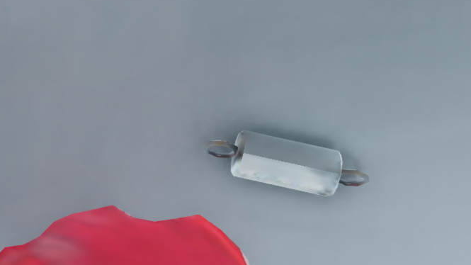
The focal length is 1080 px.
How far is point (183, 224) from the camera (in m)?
0.105
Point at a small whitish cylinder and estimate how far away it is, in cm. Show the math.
Pixel: (278, 155)
Endpoints: (202, 145), (369, 181)
Apparent span = √((369 - 202)² + (181 - 145)²) = 171 px
Real span ≈ 2.6 cm
Depth = focal length × real span / apparent span = 1080 × 2.6 / 171 = 16.4 cm
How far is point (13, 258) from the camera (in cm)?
11.7
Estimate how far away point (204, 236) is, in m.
0.106
